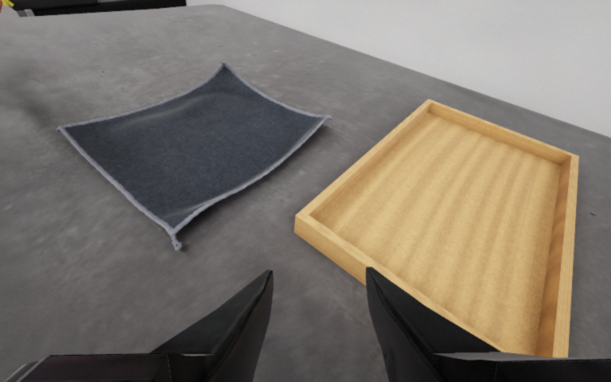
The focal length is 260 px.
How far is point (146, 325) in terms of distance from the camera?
0.179 meters

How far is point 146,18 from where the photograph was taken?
0.648 metres

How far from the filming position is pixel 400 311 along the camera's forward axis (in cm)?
8.1

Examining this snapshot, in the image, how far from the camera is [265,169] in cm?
29.0

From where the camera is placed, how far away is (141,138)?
1.018 feet

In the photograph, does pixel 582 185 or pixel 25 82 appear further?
pixel 25 82

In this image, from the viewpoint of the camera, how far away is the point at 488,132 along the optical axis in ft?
1.230

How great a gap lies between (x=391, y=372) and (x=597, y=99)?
58.1 centimetres

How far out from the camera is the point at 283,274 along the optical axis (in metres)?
0.213

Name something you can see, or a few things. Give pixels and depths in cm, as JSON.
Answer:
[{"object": "dark grey cloth", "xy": [201, 150], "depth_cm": 29.9}, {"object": "wooden tray wall", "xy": [478, 126], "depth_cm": 37.9}]

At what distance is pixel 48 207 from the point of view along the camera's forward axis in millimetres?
238

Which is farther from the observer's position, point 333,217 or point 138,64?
point 138,64

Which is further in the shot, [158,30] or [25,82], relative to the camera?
[158,30]

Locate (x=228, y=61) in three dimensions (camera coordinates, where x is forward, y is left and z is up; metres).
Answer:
(0.506, 0.149, 0.251)

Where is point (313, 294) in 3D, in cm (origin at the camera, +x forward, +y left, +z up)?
(20.4, -0.6, -8.0)

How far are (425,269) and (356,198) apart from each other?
9.0cm

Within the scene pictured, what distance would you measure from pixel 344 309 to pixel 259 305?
0.406 feet

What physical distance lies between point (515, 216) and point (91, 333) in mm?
379
